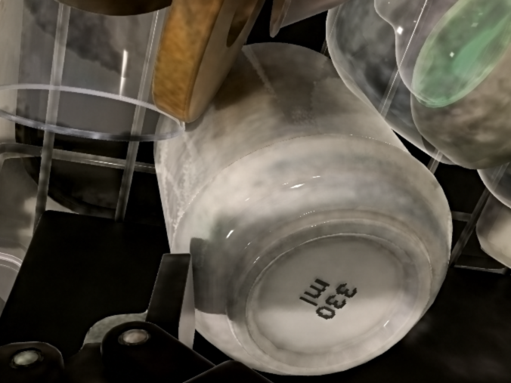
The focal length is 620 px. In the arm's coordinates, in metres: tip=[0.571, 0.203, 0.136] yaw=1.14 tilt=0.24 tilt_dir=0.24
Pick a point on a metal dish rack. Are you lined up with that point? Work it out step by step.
Metal dish rack: pixel (46, 292)
Where the gripper would land: (256, 87)
Offset right in the picture: about -0.088 m
Offset up in the picture: about -0.023 m
Picture right, in the arm's axes = (cos(yaw), sin(yaw)) = (cos(1.14), sin(1.14)) = (0.418, 0.909)
Picture up, in the arm's axes = (-sin(yaw), cos(yaw)) = (-0.909, 0.418)
Move = offset right * picture right + offset up * picture up = -0.088 * (0.418, 0.909) + (-0.023) * (-0.909, 0.418) = (-0.016, -0.090) m
Target = tip + move = (0.571, 0.203) + (-0.016, -0.090) = (0.555, 0.113) m
Length of the move = sqrt((-0.016)^2 + (-0.090)^2) = 0.091 m
Lined up (within 0.02 m)? 0.091 >= 0.02, so no
